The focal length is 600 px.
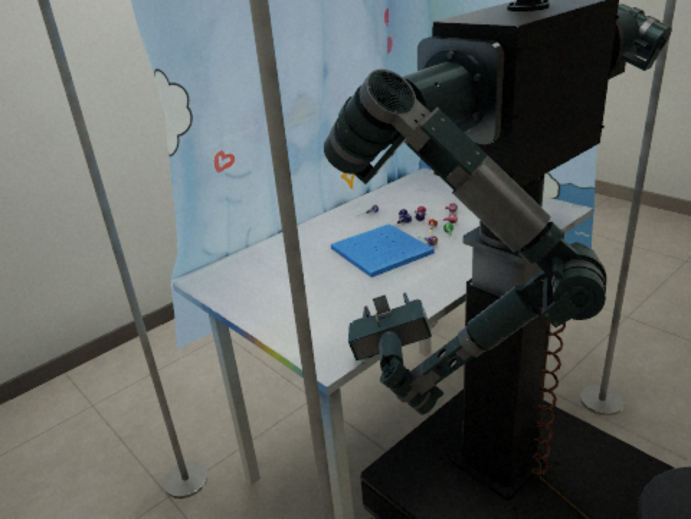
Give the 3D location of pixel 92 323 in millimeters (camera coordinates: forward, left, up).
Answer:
(2470, 1058, -269)

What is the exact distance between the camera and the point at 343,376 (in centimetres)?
116.8

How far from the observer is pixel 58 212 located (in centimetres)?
223.1

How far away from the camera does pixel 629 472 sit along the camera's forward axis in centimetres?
148.1

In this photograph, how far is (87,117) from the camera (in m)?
2.197

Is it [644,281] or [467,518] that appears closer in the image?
[467,518]

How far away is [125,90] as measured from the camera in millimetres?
2266

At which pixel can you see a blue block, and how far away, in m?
[392,242], 1.604 m

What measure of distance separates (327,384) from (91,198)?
157.3 centimetres

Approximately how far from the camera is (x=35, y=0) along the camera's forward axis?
1965 mm

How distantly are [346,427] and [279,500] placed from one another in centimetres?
35.5

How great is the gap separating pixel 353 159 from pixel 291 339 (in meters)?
0.552

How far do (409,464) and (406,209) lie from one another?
0.733 meters

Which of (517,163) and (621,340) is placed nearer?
(517,163)

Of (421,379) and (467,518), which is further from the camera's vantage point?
(467,518)

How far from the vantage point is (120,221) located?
2.414 m

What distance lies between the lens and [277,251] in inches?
64.72

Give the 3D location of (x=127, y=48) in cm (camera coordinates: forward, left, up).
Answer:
(222.2, 82.1, 79.3)
